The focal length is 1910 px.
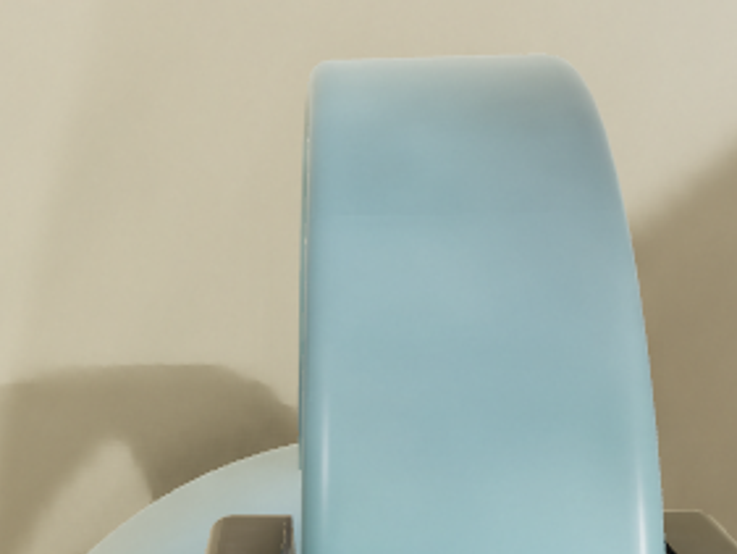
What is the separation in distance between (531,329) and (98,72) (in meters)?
0.156

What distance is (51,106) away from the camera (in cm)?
28.6

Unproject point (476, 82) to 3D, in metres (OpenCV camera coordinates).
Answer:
(0.010, -0.017, 0.170)

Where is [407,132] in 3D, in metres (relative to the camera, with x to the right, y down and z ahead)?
(0.003, -0.012, 0.161)

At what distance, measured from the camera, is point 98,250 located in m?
0.285

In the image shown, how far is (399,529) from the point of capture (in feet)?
0.446

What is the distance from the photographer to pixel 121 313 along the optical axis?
11.23 inches

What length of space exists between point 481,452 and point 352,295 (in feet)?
0.053

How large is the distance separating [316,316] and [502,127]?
0.090 ft

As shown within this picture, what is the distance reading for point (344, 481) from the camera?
13.7cm

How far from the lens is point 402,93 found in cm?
16.8

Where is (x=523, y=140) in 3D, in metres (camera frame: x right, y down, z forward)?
(0.013, -0.011, 0.160)

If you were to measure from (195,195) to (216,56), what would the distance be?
0.069ft

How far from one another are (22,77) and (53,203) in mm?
20

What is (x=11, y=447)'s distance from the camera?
0.932 ft

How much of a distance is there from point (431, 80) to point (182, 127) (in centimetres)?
12.0

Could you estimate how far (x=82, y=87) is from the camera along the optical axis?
0.286 metres

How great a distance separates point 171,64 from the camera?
28.7 cm
